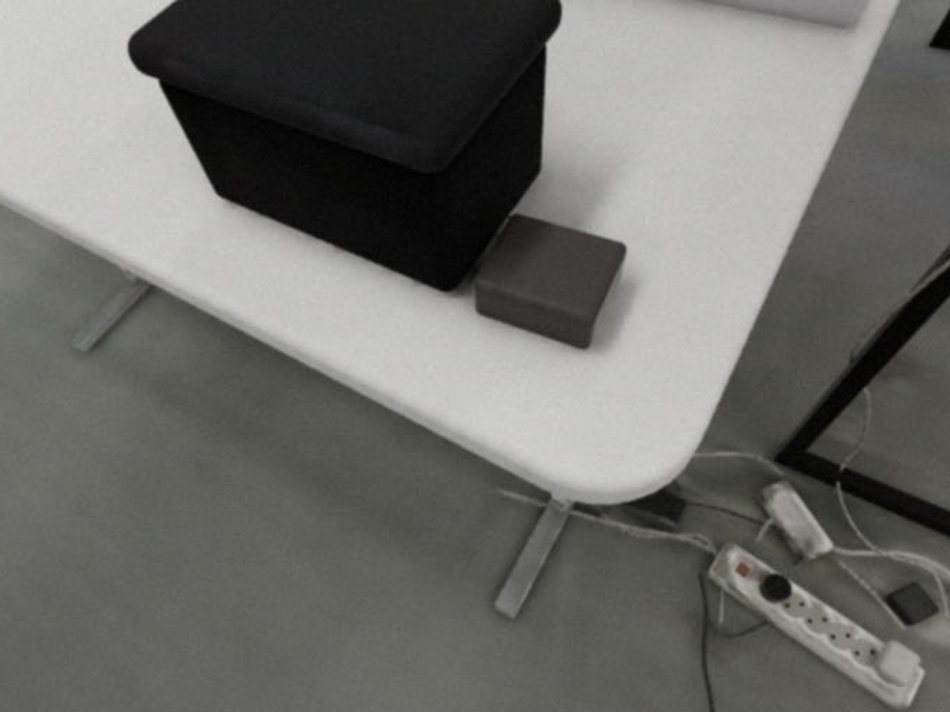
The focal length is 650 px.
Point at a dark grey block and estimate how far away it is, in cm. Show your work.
Position in the image: (541, 297)
Edges: (487, 257), (611, 299)
Size in pixels = sqrt((611 - 487)**2 + (299 - 257)**2) = 131 px
Actual size ~ 6.1 cm
Distance = focal length * actual size / size in pixels = 650 * 6.1 / 131 = 30.3 cm
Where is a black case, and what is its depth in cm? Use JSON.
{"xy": [451, 62], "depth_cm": 26.7}
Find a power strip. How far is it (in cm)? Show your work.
Position in the image: (821, 635)
Edges: (802, 645), (830, 606)
Size in pixels = sqrt((830 - 802)**2 + (645 - 606)**2) = 48 px
Actual size ~ 6.4 cm
Distance = focal length * actual size / size in pixels = 650 * 6.4 / 48 = 86.7 cm
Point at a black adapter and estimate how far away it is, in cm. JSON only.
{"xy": [908, 597], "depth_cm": 87.2}
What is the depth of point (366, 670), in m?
0.935
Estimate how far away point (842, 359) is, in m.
1.093
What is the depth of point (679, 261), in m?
0.331
